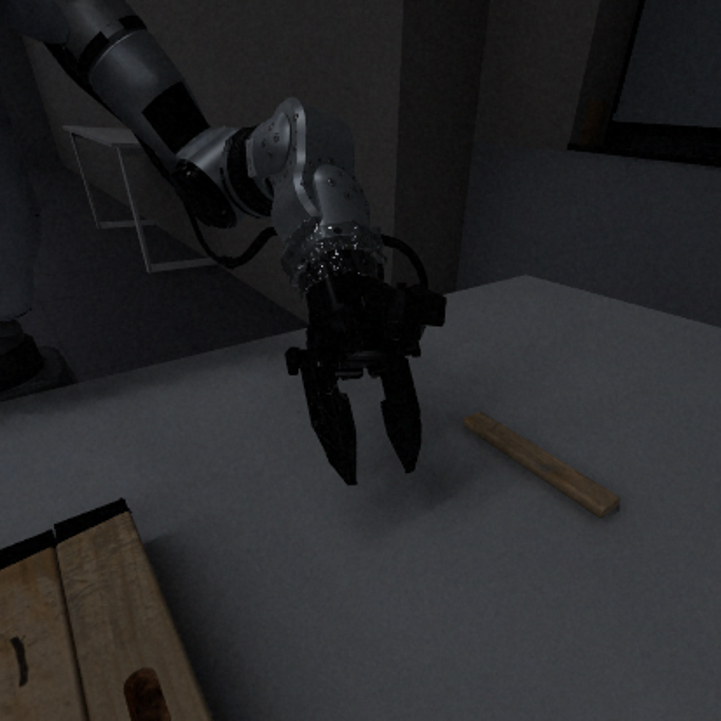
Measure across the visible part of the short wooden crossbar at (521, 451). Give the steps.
True span ≈ 13.9 cm
Edge pixels: (465, 417), (613, 509)
Span in pixels = √((613 − 465)² + (509 − 417)²) = 174 px
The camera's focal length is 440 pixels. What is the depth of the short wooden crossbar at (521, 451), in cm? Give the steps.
Depth = focal length × true span ÷ span in pixels = 440 × 13.9 ÷ 174 = 35.1 cm
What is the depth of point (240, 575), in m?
0.256
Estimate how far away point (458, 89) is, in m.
1.663
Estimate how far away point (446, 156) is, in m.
1.759
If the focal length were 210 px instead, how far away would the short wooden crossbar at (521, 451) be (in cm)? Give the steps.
Depth = focal length × true span ÷ span in pixels = 210 × 13.9 ÷ 174 = 16.8 cm
